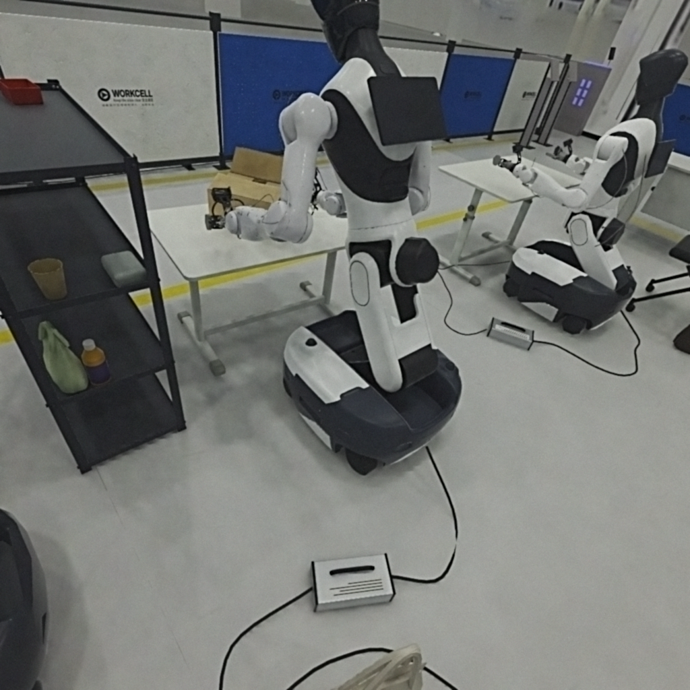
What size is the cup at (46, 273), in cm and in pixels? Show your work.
Real span ≈ 10.9 cm
Endpoints: (44, 258), (50, 299)
Span in the image = sqrt((50 - 44)^2 + (299 - 258)^2) = 41 px
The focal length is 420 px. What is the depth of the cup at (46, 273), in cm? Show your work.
Distance from the camera = focal length * real span / span in the image = 420 * 10.9 / 41 = 111.7 cm
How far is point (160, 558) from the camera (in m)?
1.34
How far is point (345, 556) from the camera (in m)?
1.43
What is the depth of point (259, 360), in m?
2.09
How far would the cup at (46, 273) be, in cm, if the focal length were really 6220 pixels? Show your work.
Distance from the camera = focal length * real span / span in the image = 6220 * 10.9 / 41 = 1653.6 cm
